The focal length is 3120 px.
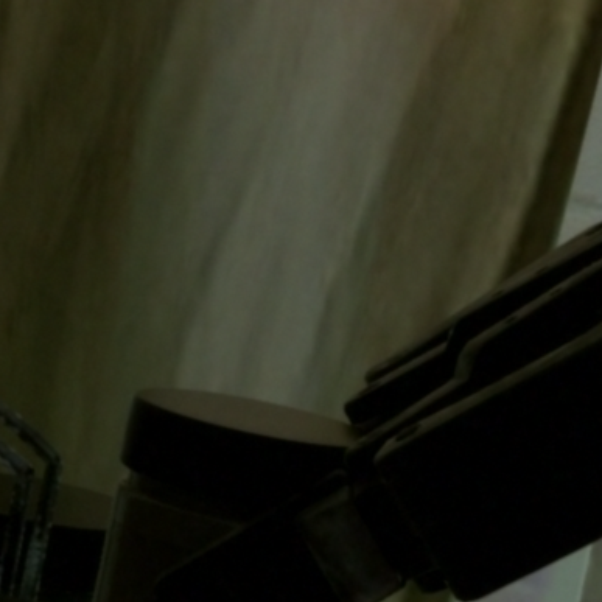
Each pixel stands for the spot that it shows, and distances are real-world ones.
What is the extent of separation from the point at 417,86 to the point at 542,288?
42.44 inches

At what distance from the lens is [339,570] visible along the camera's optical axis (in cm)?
50.4

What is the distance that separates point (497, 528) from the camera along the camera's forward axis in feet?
1.591

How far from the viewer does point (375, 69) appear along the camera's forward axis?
1611 mm

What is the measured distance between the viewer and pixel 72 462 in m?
1.561

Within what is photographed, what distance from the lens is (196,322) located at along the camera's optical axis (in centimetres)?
157.5

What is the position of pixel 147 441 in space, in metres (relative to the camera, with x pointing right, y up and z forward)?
(-0.026, -0.024, 0.528)

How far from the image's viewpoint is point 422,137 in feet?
5.327

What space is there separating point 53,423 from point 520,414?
1.094 metres

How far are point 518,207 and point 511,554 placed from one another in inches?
44.71

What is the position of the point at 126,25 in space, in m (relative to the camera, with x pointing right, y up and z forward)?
(-0.086, 0.135, 1.533)

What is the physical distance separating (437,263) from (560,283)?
3.615ft

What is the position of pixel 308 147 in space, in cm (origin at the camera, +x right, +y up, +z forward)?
(0.4, 7.9, 159.8)

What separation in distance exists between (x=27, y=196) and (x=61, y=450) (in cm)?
12.9

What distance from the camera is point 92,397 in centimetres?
155.7

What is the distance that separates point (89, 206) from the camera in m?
1.544

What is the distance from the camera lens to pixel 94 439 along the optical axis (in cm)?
156.1
